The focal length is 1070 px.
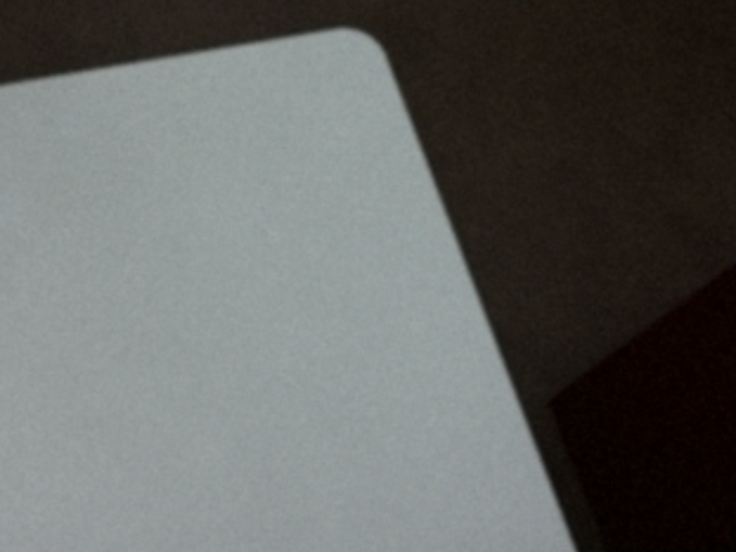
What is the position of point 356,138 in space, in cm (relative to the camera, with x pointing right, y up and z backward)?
(-1.3, 13.3, -104.6)

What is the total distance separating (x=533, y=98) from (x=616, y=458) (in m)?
0.72

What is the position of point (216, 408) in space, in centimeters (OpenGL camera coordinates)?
(-13.0, -11.3, -91.0)

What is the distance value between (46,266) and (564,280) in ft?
3.83

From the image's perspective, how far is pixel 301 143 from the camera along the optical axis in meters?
1.03

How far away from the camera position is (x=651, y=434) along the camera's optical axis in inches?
61.17

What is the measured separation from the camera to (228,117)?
40.28 inches

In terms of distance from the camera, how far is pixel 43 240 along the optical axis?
0.93 meters

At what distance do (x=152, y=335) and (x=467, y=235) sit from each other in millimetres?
1055

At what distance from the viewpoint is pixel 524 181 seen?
77.86 inches

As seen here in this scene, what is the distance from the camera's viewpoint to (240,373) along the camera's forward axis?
3.041ft

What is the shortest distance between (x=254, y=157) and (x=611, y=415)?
83.7cm

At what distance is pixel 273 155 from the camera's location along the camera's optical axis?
101.8 cm

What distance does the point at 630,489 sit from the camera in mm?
1636

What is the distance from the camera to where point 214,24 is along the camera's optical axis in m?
1.96

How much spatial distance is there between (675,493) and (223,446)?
837 mm

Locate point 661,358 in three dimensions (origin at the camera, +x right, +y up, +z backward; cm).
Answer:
(37.9, -10.8, -149.4)
